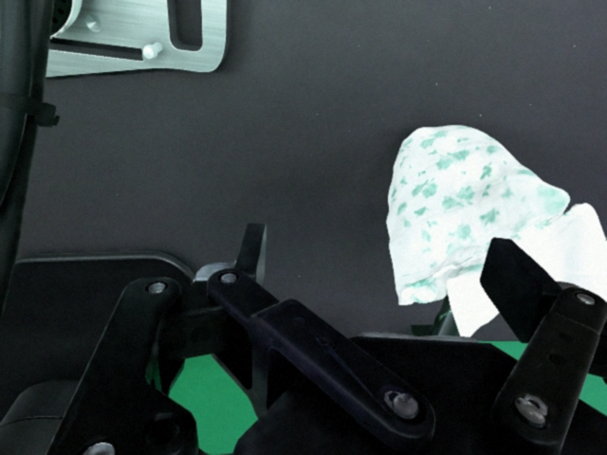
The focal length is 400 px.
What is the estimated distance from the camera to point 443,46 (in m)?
0.36

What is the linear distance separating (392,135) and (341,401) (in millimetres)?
367

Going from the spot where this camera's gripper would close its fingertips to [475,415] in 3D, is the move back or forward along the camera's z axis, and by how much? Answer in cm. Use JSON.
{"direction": "back", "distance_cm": 9.3}

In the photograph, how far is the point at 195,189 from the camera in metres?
0.46

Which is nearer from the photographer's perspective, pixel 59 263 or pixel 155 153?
pixel 155 153

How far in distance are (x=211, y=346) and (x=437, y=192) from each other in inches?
9.97

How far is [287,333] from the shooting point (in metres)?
0.09

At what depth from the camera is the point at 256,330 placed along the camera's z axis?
93 mm

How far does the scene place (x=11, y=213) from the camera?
8.9 centimetres

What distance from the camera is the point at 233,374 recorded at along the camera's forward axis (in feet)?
0.36

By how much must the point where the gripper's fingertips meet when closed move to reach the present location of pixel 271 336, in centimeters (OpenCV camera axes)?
(-3.5, 2.0, -8.3)

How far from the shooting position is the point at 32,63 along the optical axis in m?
0.09

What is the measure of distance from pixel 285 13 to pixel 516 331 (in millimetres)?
319

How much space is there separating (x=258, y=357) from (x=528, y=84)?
39.2 centimetres

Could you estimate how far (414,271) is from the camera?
32.6 cm

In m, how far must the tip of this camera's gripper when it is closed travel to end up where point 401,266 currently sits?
0.18

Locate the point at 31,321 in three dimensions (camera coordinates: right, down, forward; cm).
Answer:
(-28.6, 9.9, 42.5)

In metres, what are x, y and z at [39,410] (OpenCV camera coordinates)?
(-0.204, 0.142, 0.313)

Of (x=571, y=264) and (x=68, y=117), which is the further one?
(x=68, y=117)

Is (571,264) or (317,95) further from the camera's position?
(317,95)

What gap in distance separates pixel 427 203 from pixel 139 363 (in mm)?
279

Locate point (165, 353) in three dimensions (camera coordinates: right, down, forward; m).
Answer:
(-0.037, 0.034, 0.109)

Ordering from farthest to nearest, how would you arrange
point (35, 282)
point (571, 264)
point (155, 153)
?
point (35, 282) → point (155, 153) → point (571, 264)

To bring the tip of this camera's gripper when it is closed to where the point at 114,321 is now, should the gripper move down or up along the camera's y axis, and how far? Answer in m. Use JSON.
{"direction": "down", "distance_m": 0.018}

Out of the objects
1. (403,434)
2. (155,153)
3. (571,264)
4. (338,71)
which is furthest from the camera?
(155,153)

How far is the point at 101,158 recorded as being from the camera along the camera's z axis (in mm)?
439
